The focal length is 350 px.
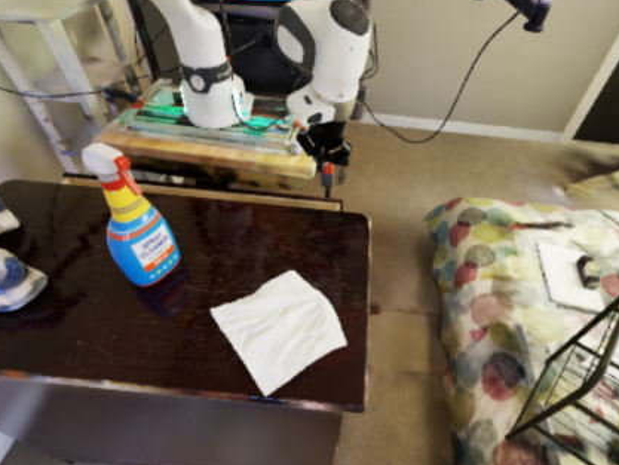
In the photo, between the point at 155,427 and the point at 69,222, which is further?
the point at 69,222

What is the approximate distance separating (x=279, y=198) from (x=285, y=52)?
1.300 ft

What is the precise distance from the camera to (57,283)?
0.723m

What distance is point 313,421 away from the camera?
0.612 m

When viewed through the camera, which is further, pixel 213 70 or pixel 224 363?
pixel 213 70

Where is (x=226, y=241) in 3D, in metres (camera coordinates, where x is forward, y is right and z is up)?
(0.809, -0.182, -0.024)

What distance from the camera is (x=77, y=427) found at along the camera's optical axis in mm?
801

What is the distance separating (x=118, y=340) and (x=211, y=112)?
24.42 inches

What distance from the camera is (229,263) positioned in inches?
29.91

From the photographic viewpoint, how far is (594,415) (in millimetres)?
585

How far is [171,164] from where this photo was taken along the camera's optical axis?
3.434 feet

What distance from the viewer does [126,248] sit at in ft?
2.118

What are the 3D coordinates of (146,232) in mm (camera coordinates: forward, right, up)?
(658, -287, -5)

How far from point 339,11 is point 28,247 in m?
0.763

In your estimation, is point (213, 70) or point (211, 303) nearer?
point (211, 303)

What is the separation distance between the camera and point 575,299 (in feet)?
3.659

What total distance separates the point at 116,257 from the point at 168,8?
21.44 inches
